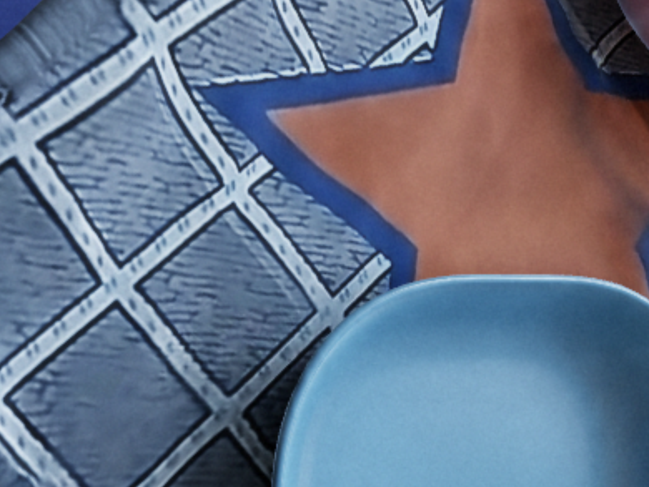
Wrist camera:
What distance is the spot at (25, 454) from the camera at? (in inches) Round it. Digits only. 7
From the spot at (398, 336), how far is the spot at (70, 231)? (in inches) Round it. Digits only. 4
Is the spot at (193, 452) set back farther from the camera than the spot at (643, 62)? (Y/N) N.
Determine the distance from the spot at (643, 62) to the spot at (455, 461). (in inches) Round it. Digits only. 6
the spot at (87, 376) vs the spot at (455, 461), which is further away spot at (455, 461)
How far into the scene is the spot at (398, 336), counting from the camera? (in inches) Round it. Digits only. 9
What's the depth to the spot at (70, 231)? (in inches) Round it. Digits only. 7
